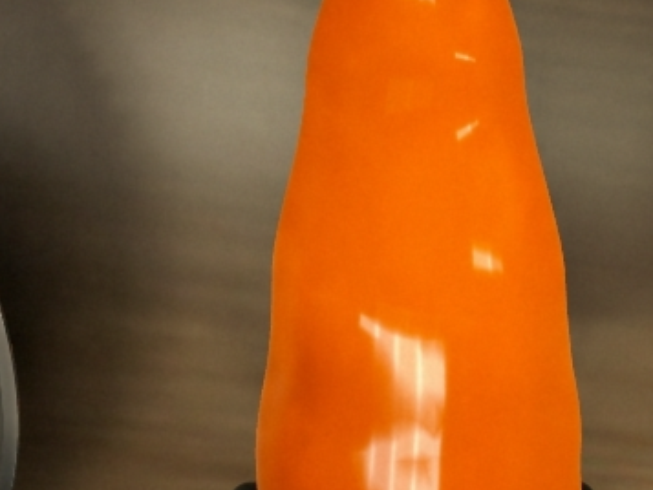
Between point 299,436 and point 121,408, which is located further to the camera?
point 121,408

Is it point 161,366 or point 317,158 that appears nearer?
point 317,158

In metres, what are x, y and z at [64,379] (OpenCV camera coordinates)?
(-0.039, 0.020, 0.142)

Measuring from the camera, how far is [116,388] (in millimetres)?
142

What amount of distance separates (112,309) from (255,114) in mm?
38

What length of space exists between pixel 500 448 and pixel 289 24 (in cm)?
6.3

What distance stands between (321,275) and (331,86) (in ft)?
0.049

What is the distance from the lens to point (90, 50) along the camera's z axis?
0.389 ft

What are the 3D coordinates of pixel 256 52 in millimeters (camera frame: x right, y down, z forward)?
(-9, -25, 116)

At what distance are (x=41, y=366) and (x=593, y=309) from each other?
83 mm

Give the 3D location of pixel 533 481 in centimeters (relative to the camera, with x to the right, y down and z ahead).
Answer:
(1.8, 2.0, 7.7)

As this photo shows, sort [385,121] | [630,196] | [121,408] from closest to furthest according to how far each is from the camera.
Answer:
1. [385,121]
2. [630,196]
3. [121,408]

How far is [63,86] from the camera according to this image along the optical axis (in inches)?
4.76

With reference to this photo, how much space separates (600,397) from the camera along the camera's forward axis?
13.4cm

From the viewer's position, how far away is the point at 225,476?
0.148 metres

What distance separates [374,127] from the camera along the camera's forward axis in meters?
0.069

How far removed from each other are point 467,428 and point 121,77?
0.231 ft

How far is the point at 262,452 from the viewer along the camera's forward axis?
0.084m

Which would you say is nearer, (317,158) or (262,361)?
(317,158)

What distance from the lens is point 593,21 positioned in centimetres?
11.0

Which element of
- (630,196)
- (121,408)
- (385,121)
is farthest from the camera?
(121,408)

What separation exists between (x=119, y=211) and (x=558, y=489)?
2.90 inches

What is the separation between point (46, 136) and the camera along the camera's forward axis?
4.90 inches
